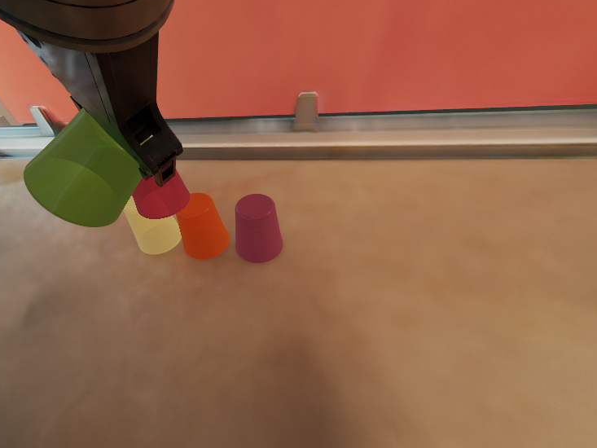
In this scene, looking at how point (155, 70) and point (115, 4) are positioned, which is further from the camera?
point (155, 70)

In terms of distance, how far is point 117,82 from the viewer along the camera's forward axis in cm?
8.3

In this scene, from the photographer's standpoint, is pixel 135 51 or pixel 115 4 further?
pixel 135 51

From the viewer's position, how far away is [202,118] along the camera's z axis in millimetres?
693

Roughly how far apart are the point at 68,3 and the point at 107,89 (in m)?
0.04

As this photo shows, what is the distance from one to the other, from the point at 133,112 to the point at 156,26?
0.06 metres

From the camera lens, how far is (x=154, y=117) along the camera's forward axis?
0.411 feet

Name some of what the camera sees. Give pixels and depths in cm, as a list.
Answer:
- purple cup (257, 230): 31.9 cm
- orange red cup (205, 235): 32.9 cm

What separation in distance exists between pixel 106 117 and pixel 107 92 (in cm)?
3.6

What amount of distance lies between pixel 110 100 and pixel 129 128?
0.125 feet

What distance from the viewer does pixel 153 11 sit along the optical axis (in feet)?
0.20

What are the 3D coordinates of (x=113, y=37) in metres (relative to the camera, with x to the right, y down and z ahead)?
(-0.049, -0.048, 0.059)

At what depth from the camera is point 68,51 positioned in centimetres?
7.7

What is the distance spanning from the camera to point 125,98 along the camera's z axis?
0.10 metres

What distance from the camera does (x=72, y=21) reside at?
0.05m

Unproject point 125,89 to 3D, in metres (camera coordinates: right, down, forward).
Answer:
(-0.071, -0.054, 0.090)

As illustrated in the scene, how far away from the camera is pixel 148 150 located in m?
0.13
